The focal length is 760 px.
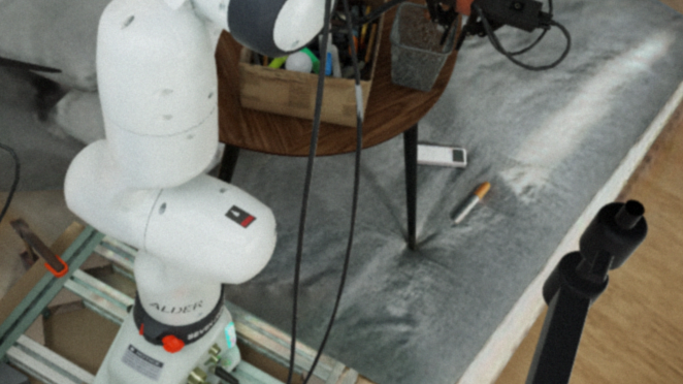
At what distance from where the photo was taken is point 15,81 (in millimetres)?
1820

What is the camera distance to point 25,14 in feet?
5.062

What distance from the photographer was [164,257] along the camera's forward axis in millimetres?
839

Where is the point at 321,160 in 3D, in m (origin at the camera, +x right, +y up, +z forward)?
(-0.047, 0.073, 1.750)

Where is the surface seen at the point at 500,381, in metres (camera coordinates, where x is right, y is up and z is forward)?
(0.418, -0.497, 1.999)

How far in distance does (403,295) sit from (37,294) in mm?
730

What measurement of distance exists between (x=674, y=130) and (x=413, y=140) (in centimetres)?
148.8

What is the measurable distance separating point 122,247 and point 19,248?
1.015m

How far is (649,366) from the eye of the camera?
6.768ft

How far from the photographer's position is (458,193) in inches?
68.87

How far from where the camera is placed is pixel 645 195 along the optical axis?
2391 mm

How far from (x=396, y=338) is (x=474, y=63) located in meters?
0.794

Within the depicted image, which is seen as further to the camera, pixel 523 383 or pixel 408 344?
pixel 523 383

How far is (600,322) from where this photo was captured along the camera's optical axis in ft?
6.971

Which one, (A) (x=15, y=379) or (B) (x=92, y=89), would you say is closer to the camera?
(A) (x=15, y=379)

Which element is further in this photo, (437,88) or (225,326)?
(437,88)

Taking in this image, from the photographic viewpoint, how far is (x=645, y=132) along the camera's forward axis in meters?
1.980
